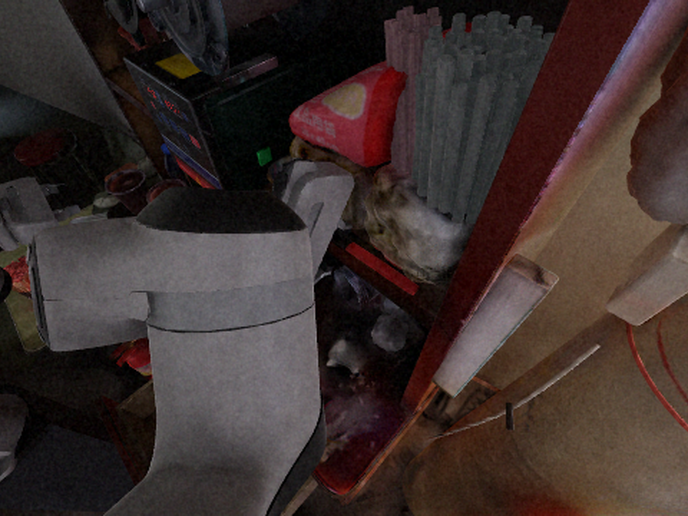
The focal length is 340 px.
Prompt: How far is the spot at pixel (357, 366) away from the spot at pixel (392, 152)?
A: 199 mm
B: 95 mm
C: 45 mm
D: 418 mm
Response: D: 418 mm

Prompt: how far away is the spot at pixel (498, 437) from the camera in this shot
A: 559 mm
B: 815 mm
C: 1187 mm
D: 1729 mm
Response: A: 559 mm

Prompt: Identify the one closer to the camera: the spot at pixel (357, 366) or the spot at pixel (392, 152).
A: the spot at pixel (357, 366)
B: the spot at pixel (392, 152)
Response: B: the spot at pixel (392, 152)

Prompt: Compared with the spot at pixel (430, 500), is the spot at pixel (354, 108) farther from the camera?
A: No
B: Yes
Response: A: No

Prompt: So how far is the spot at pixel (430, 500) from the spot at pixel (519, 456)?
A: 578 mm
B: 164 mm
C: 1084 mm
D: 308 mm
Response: A: 578 mm

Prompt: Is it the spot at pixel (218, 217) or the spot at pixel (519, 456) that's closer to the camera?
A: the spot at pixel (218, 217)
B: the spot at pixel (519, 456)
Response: A: the spot at pixel (218, 217)

